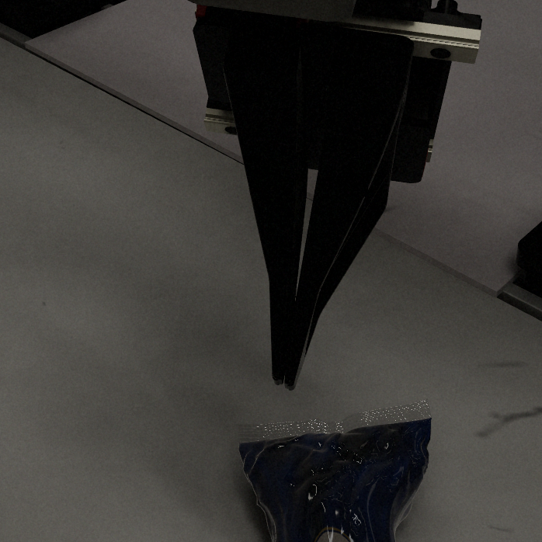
Give the range difference of the surface at (154, 376) relative to the pasta bag at pixel (310, 512).
A. 181 millimeters B. 278 millimeters C. 118 millimeters D. 427 millimeters
Answer: C.
Along the viewing direction, how far away is the surface at (135, 533)?
A. 992 millimeters B. 491 millimeters
Answer: B.
Please compute the straight-line distance between the surface at (150, 272) and the pasta bag at pixel (310, 512).
A. 104 millimeters B. 71 millimeters C. 152 millimeters D. 222 millimeters
Answer: D.
Between the surface at (23, 161) and the surface at (108, 269), how far is it?
A. 127 millimeters B. 261 millimeters C. 535 millimeters
Answer: A.
What depth would a depth sensor at the camera report for the surface at (108, 269)?
A. 151 millimeters B. 631 millimeters C. 1289 millimeters D. 309 millimeters
Answer: B.
